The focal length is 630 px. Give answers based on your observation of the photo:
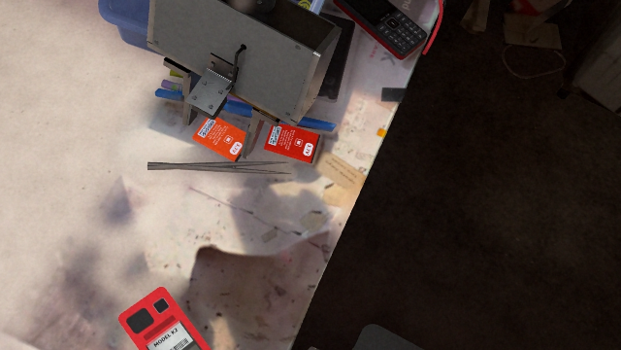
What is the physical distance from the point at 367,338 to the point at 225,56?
95.8 cm

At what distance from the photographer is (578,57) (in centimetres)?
163.7

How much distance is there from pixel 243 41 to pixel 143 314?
0.247 meters

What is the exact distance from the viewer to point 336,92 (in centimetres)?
68.0

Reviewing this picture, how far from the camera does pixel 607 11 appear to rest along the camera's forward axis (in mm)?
1555

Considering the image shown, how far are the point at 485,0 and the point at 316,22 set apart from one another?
151.5cm

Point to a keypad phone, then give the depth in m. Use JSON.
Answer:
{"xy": [362, 12], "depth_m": 0.728}

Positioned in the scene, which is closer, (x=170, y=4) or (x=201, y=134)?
(x=170, y=4)

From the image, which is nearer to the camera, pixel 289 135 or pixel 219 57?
pixel 219 57

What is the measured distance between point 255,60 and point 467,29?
144.6 centimetres

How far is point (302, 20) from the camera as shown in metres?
0.496

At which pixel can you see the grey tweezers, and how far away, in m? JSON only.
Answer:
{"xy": [199, 165], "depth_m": 0.618}

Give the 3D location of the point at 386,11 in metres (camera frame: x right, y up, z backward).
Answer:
(0.089, 0.192, -0.734)

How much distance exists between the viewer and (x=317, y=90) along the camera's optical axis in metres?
0.550

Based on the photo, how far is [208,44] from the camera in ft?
1.700

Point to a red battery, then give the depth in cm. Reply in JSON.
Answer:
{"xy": [292, 139], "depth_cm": 64.7}

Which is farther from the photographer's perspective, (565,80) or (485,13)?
(485,13)

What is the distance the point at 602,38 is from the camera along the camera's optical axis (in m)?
1.538

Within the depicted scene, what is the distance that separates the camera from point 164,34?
1.747ft

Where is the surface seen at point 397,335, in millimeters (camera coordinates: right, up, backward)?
(188, -348, -1355)
